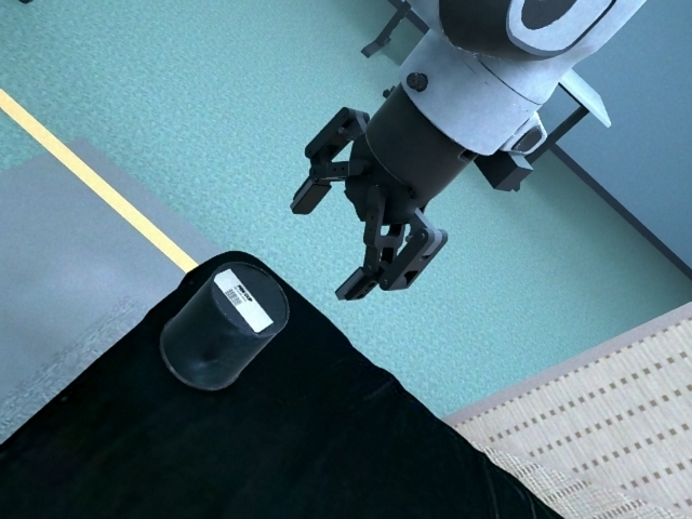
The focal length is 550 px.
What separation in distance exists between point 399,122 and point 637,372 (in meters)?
0.938

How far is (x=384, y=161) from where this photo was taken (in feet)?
1.243

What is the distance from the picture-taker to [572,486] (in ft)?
3.785

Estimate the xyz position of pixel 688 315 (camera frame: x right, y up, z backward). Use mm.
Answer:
(633, -103, -1021)

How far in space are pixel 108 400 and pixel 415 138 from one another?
1.094 ft

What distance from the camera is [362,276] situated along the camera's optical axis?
0.431 meters

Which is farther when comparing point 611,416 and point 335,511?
point 611,416

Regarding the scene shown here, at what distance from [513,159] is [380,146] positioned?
0.104 meters

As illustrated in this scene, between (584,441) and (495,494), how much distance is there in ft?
1.803

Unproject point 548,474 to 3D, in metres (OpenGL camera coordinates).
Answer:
(0.438, -0.463, -1.192)

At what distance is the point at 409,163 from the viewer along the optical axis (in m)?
0.373

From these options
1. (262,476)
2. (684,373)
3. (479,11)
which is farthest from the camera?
(684,373)

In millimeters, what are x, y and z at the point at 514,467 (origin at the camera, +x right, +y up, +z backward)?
(380, -471, -1249)

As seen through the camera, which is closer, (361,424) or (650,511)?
(361,424)

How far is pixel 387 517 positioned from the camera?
567 mm

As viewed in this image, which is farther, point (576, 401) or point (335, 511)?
point (576, 401)

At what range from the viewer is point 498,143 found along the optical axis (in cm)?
36.5

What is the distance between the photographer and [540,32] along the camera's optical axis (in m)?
0.261

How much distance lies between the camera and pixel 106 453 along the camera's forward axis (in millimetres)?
440

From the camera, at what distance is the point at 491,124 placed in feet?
1.131

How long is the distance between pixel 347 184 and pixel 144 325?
25.3 centimetres

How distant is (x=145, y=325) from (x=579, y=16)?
447 millimetres

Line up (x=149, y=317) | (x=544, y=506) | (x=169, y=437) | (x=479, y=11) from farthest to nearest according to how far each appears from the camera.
(x=544, y=506)
(x=149, y=317)
(x=169, y=437)
(x=479, y=11)
